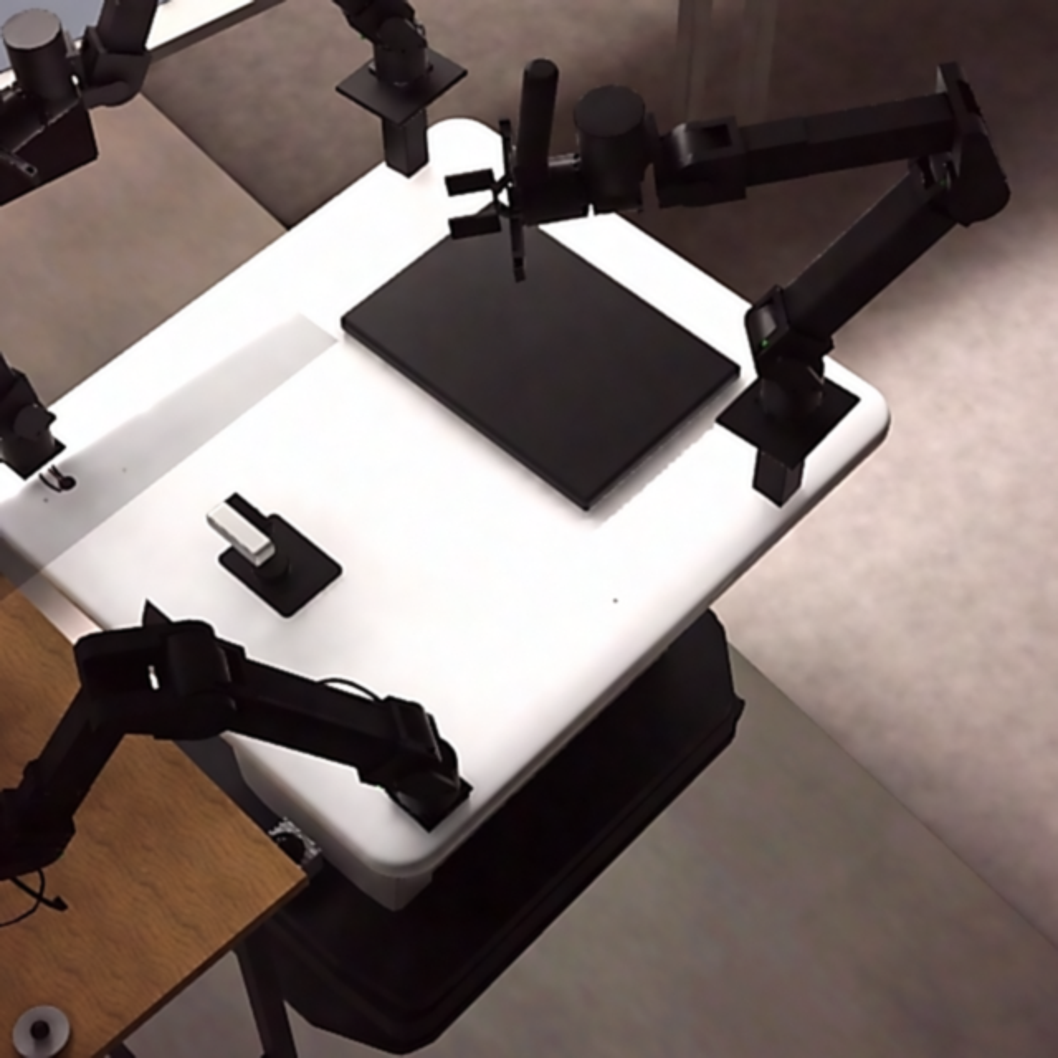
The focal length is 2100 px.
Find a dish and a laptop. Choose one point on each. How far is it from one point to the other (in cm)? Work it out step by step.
Dish: at (57, 1037), depth ≈ 193.7 cm
Laptop: at (500, 344), depth ≈ 235.3 cm
Offset in the image plane ≈ 78.5 cm
Depth offset = 235.3 − 193.7 = 41.6 cm
Straight-line distance = √(offset in the image plane² + depth offset²) = √(78.5² + 41.6²) = 88.8 cm
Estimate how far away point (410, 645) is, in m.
2.150
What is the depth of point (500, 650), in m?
2.147
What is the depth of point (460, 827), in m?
2.041
